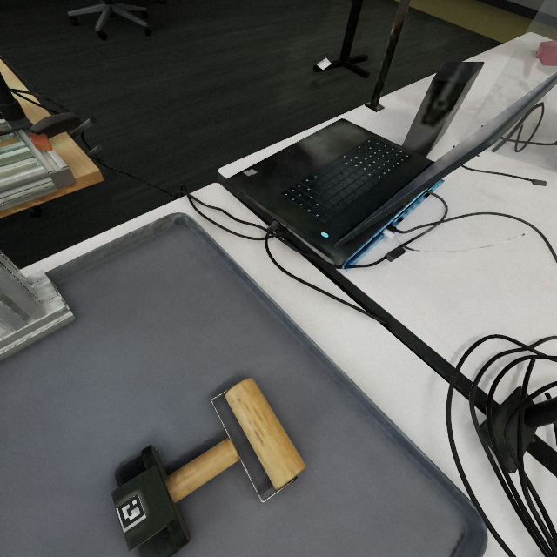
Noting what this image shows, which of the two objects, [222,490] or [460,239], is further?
[460,239]

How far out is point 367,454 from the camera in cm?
39.9

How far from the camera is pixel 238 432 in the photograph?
39.7cm

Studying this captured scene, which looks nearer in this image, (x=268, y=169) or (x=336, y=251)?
(x=336, y=251)

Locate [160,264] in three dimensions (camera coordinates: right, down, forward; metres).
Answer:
(-0.195, -0.024, 0.527)

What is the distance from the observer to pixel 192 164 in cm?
179.2

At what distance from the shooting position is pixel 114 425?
0.39 metres

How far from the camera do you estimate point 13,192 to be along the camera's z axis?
57.6 cm

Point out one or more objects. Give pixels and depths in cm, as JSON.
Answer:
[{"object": "black laptop", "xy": [328, 176], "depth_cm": 65.6}, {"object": "black case", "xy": [452, 90], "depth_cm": 64.9}]

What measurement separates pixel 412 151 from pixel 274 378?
0.61 metres

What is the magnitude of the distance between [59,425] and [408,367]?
46.8 centimetres

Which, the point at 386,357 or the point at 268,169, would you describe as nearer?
the point at 386,357

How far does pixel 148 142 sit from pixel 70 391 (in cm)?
180.6

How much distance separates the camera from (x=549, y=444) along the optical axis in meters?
0.41

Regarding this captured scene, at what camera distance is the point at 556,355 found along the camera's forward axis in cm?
49.2

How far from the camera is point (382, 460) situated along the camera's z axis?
0.40 m

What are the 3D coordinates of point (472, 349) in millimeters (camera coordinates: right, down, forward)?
(281, 103, 463)

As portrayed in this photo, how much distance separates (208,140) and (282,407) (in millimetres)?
1873
